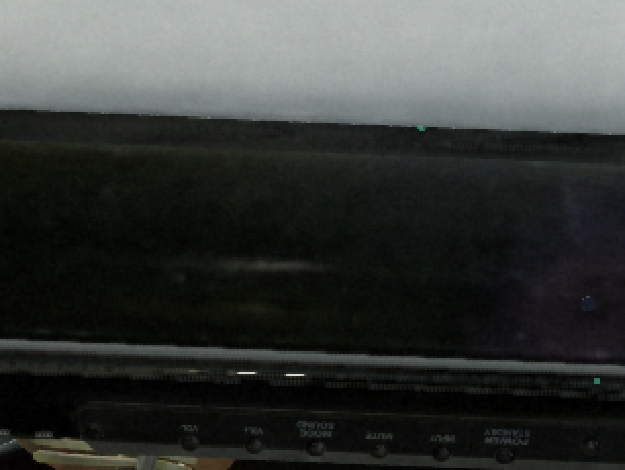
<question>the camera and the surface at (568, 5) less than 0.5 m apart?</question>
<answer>Yes.</answer>
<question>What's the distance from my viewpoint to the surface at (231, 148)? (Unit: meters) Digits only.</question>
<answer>0.250</answer>
